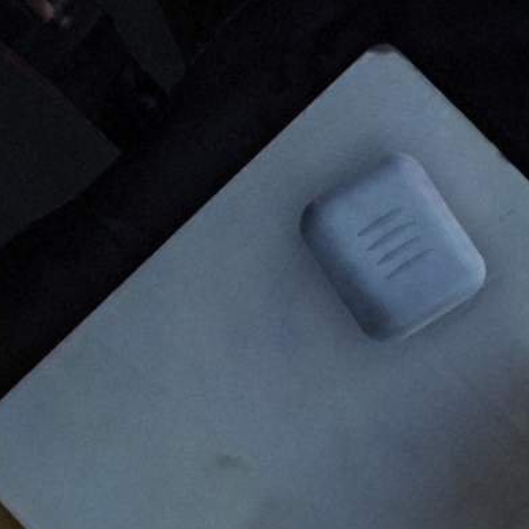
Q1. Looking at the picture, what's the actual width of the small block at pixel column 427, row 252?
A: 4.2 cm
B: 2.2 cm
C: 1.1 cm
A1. A: 4.2 cm

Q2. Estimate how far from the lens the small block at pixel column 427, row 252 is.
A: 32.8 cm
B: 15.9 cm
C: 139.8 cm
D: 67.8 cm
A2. B: 15.9 cm

